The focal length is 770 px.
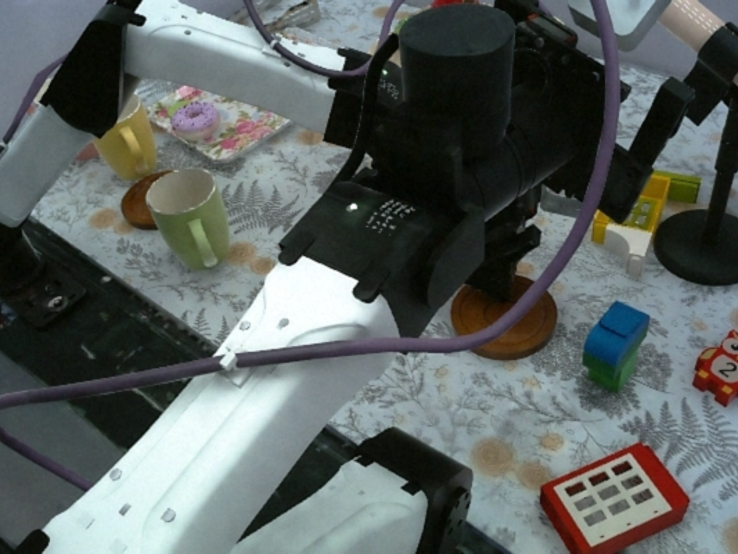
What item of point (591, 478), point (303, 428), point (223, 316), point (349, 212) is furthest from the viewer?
point (223, 316)

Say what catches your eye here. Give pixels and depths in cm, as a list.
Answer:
- red owl toy (734, 377): 70.3 cm
- blue curved toy brick (615, 334): 68.1 cm
- black microphone stand (709, 234): 81.5 cm
- dark green toy brick (604, 366): 68.9 cm
- green cup (183, 219): 84.6 cm

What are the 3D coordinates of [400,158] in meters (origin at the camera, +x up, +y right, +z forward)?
(0.062, 0.017, 0.400)

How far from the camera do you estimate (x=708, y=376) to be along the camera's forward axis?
70.8cm

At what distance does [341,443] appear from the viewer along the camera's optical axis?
2.435 feet

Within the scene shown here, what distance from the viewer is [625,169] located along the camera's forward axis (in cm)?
47.7

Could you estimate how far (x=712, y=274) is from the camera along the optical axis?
0.799m

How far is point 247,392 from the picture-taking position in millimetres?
333

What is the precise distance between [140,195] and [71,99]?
36.0 centimetres

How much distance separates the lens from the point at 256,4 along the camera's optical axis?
1.391 metres

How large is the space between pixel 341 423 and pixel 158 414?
19.2 cm

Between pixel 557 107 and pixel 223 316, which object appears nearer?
pixel 557 107

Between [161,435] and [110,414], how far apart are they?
499 mm

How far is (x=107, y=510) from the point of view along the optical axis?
1.022ft

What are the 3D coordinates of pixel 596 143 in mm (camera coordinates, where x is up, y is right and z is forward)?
(80, 137, 461)

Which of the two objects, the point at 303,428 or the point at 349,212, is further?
the point at 349,212

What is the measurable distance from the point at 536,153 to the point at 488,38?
0.296ft

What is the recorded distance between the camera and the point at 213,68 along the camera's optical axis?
2.133 feet
